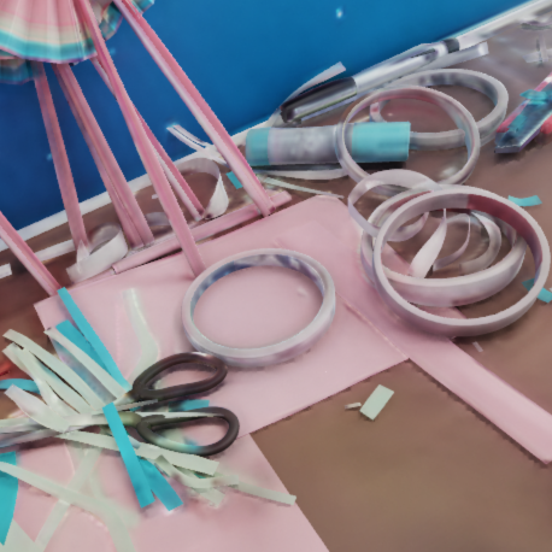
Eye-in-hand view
The real-world distance between pixel column 445, row 360 and pixel column 447, row 244 is approximately 9.4 centimetres.
Of the pair pixel column 174, row 379 and pixel column 447, row 244, the one farther out is pixel column 447, row 244.
Between pixel column 379, row 546 and pixel column 445, row 360, the one more in the foreground is pixel column 379, row 546.
The camera sees pixel column 364, row 148 at a depth of 49.7 centimetres.
In this image, the depth of pixel column 448, row 229 is roughly 45.4 centimetres.
Pixel column 448, row 229 and pixel column 174, row 379 are 19.1 centimetres apart.
The z-distance from the camera to pixel column 506, row 547 is 30.0 centimetres.
